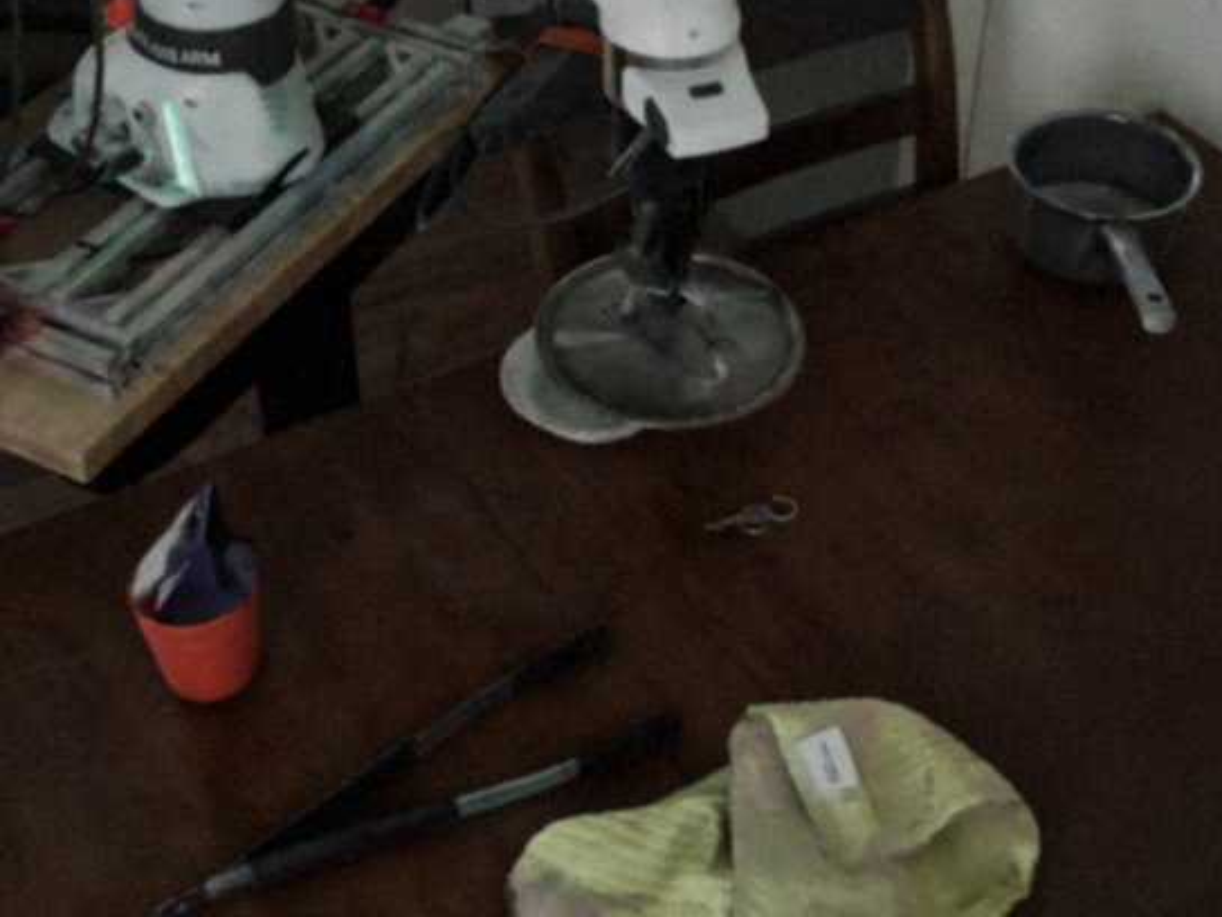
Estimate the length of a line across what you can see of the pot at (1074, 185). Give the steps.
Physical span ≈ 13.2 cm
Edge pixels: (1011, 198), (1177, 229)
Span in pixels = sqrt((1177 - 1011)^2 + (229 - 198)^2) = 169 px
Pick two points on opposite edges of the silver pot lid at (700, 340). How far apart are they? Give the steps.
Physical span ≈ 19.0 cm
Edge pixels: (534, 340), (803, 340)
Span in pixels = 803 - 534 = 269 px
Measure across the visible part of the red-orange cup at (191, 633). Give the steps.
Physical span ≈ 6.8 cm
Edge pixels: (146, 633), (258, 633)
Span in pixels = 258 - 146 = 112 px
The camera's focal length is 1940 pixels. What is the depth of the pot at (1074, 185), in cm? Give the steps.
Depth = focal length * physical span / span in pixels = 1940 * 13.2 / 169 = 151.5 cm
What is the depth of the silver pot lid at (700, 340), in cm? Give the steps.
Depth = focal length * physical span / span in pixels = 1940 * 19.0 / 269 = 137.0 cm
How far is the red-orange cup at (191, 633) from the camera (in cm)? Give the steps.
Depth = focal length * physical span / span in pixels = 1940 * 6.8 / 112 = 117.8 cm
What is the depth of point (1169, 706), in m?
1.24
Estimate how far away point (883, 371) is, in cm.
147.7
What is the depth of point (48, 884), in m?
1.12
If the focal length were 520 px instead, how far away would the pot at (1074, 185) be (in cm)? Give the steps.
Depth = focal length * physical span / span in pixels = 520 * 13.2 / 169 = 40.6 cm
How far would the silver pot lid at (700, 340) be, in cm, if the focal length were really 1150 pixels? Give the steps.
Depth = focal length * physical span / span in pixels = 1150 * 19.0 / 269 = 81.2 cm
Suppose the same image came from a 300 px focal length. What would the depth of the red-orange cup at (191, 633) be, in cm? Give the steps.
Depth = focal length * physical span / span in pixels = 300 * 6.8 / 112 = 18.2 cm
